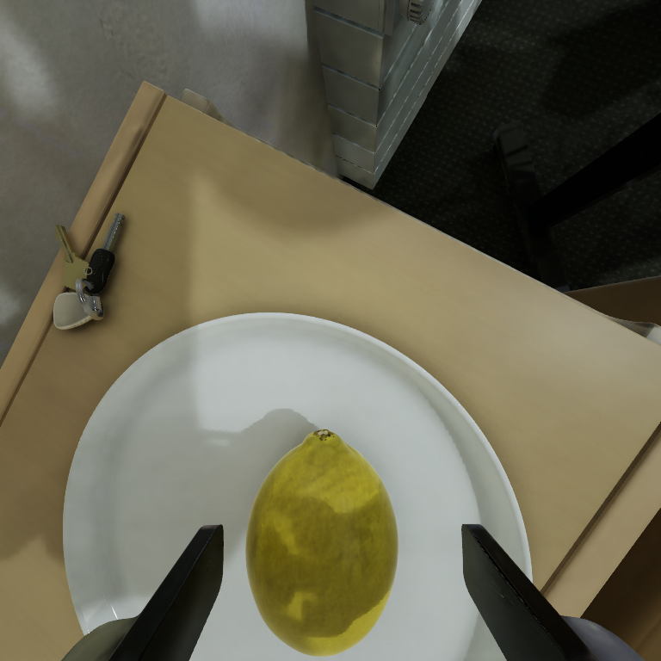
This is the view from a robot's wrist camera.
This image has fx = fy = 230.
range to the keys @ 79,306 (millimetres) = 157
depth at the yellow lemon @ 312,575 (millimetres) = 72
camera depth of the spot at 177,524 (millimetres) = 147
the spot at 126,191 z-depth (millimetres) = 161
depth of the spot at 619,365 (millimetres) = 121
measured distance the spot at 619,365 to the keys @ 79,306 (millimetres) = 330
